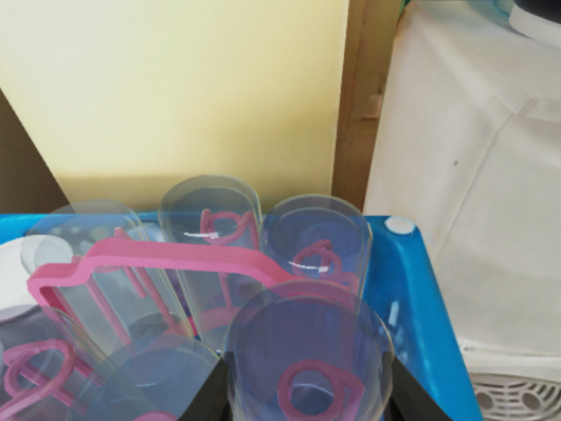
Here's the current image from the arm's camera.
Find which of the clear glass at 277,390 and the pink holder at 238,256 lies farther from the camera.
the pink holder

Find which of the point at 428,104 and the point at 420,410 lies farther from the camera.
the point at 428,104

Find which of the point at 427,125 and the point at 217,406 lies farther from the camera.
the point at 427,125

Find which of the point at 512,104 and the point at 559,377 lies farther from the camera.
the point at 559,377

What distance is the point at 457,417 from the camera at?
roughly 168 millimeters

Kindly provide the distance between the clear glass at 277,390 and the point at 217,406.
roughly 20 millimeters

